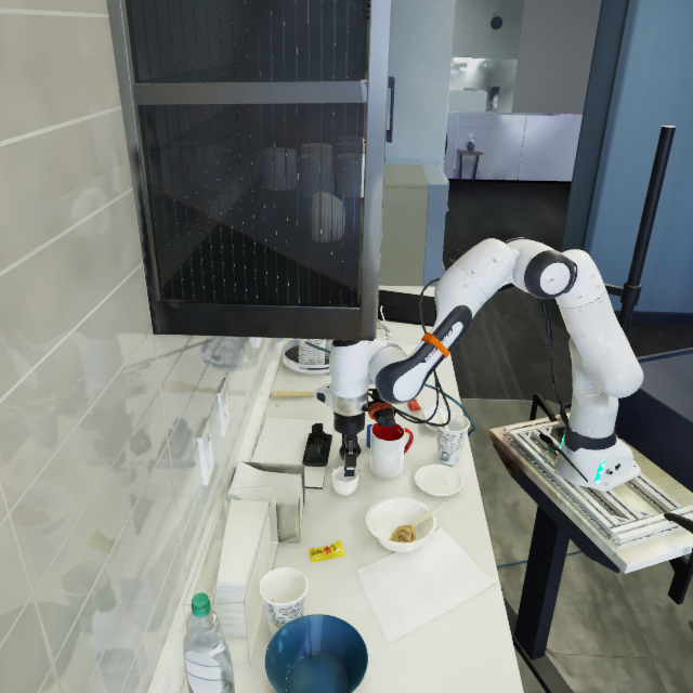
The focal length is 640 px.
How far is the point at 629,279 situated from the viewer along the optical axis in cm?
186.7

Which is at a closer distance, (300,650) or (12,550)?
(12,550)

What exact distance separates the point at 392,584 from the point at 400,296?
1.533m

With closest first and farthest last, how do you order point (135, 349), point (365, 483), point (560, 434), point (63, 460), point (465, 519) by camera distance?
point (63, 460) < point (135, 349) < point (465, 519) < point (365, 483) < point (560, 434)

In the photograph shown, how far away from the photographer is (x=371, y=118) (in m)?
0.798

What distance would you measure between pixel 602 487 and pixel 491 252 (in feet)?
2.337

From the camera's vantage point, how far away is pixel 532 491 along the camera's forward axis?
1788 millimetres

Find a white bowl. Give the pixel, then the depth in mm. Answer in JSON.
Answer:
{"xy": [379, 523], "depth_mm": 1437}

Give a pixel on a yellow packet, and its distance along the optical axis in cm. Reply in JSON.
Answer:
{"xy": [321, 556], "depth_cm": 136.3}

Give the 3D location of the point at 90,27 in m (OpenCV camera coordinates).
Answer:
(-0.288, -0.359, 0.714)

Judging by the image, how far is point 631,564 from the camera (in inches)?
57.45

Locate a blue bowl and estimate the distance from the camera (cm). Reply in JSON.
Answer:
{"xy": [324, 658], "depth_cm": 114.3}

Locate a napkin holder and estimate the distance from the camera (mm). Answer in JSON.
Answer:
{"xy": [288, 530], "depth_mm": 1387}

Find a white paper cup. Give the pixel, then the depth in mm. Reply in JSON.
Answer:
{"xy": [288, 597], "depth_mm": 1209}

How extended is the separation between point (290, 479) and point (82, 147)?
93.1 centimetres

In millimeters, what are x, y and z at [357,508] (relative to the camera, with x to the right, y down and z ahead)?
(27, 385, 1509)

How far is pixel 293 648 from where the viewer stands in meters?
1.138

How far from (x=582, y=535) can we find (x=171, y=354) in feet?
3.748

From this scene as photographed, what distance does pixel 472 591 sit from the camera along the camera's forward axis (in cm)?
128.5

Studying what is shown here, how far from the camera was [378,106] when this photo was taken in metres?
0.791

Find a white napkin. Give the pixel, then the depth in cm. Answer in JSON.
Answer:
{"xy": [426, 584], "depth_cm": 130.2}

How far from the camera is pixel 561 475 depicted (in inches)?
66.12

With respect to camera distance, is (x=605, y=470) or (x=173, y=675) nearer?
(x=173, y=675)
